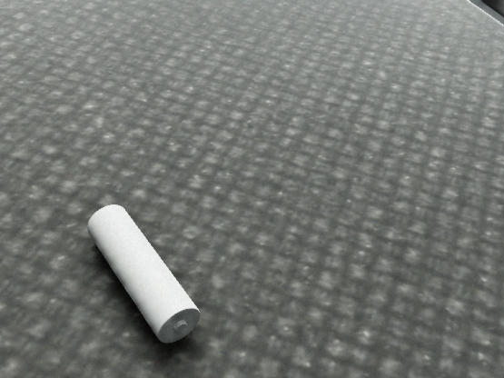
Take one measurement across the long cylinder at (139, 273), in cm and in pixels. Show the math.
Actual size ≈ 1.4 cm
Endpoints: (123, 285), (161, 259)
Apparent size = √((161 - 123)² + (285 - 259)²) = 46 px
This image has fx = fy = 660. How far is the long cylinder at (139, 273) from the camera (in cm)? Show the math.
Depth = focal length · actual size / apparent size = 660 · 1.4 / 46 = 20.1 cm
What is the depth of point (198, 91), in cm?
30.0
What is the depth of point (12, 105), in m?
0.28
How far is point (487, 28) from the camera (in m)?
0.37
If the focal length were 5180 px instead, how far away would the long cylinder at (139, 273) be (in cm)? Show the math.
Depth = focal length · actual size / apparent size = 5180 · 1.4 / 46 = 157.7 cm
